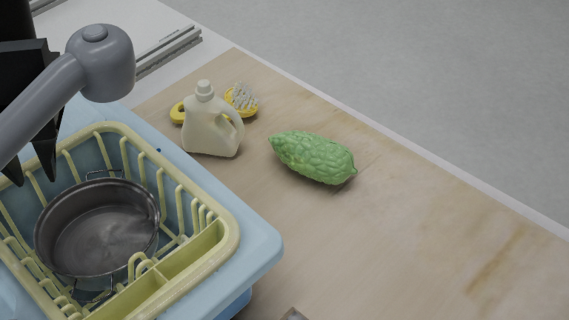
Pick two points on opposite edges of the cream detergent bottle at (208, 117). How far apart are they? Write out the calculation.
Real size ≈ 5.6 cm
Edge pixels: (185, 116), (242, 119)
Size in pixels = √((242 − 185)² + (119 − 116)²) = 57 px
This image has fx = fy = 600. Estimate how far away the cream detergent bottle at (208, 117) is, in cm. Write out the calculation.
Depth = focal length × real size / size in pixels = 600 × 5.6 / 57 = 58.9 cm
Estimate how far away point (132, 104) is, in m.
0.691
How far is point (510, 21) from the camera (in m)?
2.061
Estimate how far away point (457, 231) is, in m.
0.553
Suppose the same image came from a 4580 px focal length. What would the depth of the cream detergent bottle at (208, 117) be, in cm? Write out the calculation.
Depth = focal length × real size / size in pixels = 4580 × 5.6 / 57 = 450.0 cm
